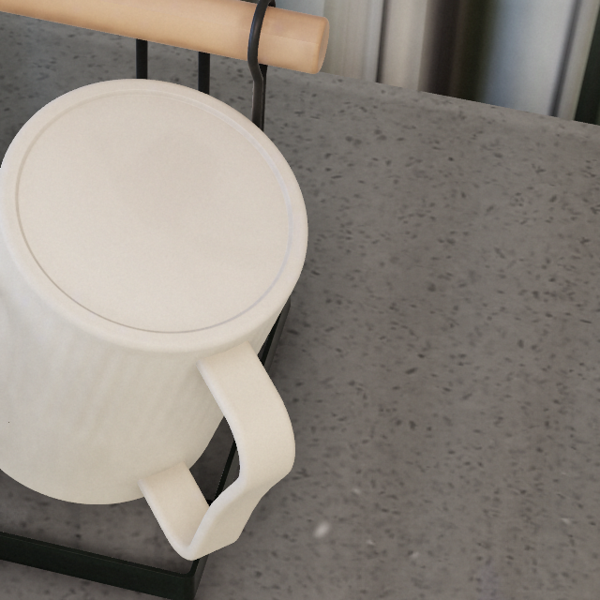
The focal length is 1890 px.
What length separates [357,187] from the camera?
27.10 inches

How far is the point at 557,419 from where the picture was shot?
2.042 feet

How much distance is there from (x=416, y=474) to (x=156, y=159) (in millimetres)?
168

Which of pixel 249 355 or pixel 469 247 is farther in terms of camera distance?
pixel 469 247

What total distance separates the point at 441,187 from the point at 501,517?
14.5 centimetres

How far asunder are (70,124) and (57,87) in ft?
0.776

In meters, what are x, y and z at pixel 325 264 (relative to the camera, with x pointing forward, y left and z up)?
(0.663, -0.009, 0.012)

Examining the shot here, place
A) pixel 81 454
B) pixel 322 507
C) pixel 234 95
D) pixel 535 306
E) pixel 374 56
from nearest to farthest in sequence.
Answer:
pixel 81 454 → pixel 322 507 → pixel 535 306 → pixel 234 95 → pixel 374 56

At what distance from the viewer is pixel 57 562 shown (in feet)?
1.871

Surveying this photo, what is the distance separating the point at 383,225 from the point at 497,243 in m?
0.041

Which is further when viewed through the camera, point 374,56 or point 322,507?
point 374,56

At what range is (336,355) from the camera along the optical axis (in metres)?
0.636

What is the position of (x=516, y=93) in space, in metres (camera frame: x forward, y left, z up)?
(0.774, -0.088, 0.084)

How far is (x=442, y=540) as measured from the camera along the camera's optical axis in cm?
59.0

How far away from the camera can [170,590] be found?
1.859 ft

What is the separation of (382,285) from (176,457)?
15.1 centimetres

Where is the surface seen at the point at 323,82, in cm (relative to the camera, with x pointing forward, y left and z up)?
(72.4, -0.9, 8.3)

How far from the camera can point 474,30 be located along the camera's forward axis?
2.517 feet

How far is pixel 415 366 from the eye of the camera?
63.5 centimetres

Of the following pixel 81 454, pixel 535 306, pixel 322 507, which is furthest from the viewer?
pixel 535 306

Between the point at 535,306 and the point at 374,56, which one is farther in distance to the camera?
the point at 374,56

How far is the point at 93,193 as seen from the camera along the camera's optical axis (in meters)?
0.476

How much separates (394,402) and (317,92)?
150 millimetres
